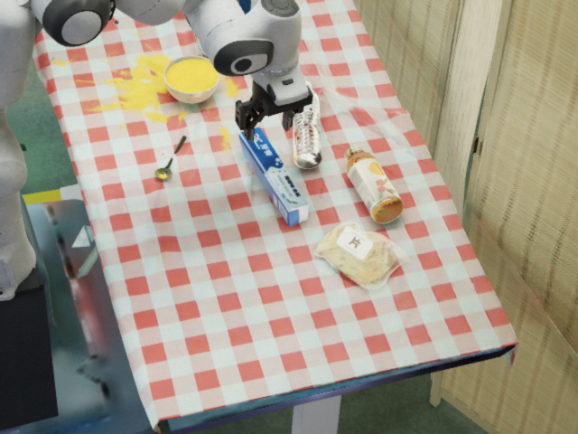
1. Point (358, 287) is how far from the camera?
10.1 feet
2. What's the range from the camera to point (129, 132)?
10.9 feet
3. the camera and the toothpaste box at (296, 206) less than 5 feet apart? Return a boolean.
false
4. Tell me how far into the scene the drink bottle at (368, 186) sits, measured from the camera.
10.4 feet
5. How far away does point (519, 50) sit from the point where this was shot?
9.7 feet
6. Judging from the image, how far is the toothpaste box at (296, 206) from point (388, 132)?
1.0 feet
